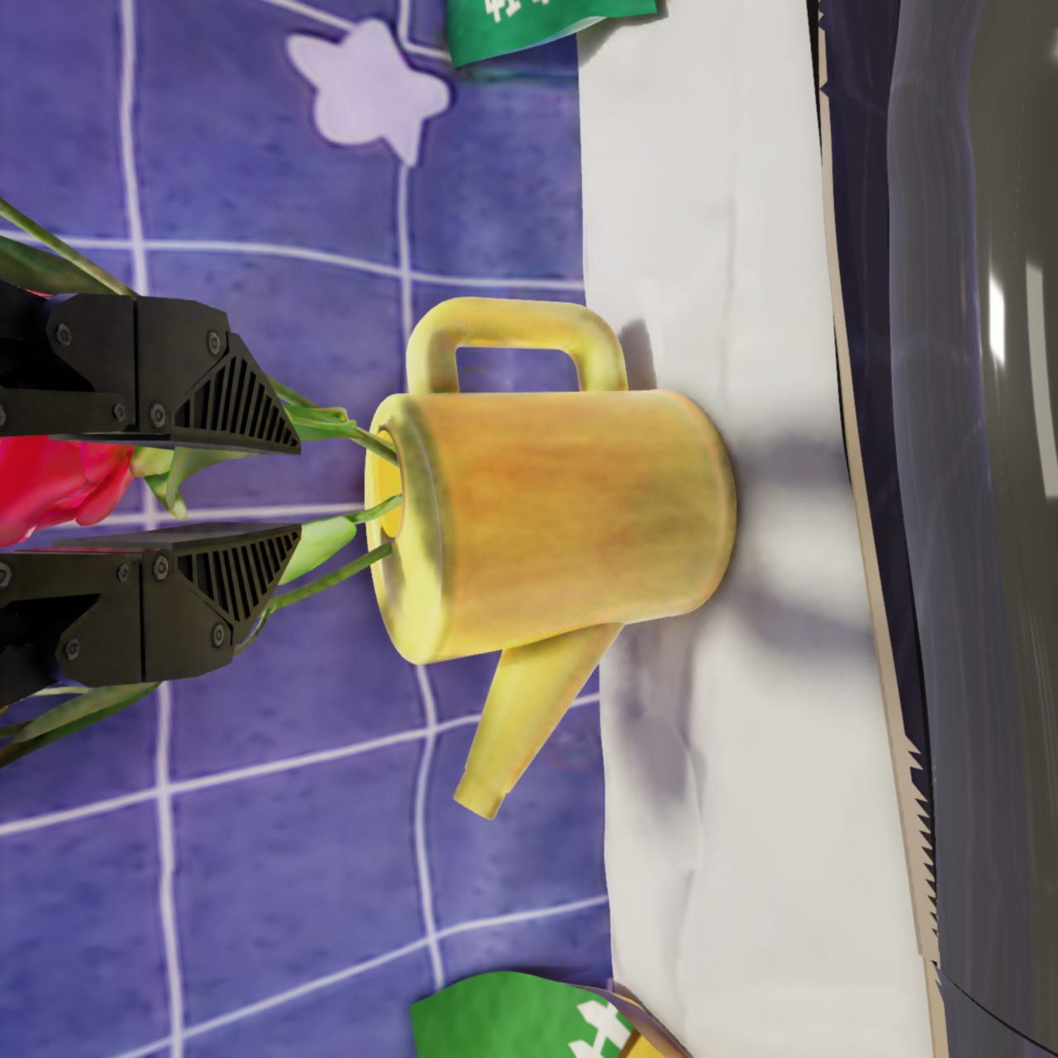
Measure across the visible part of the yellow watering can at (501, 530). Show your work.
Actual size ~ 12.3 cm
Opposite edges: (377, 409), (614, 640)
Size in pixels = sqrt((614 - 377)**2 + (640 - 409)**2) = 331 px
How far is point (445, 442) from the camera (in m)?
0.229
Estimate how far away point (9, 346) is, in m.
0.108
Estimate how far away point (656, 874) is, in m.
0.340
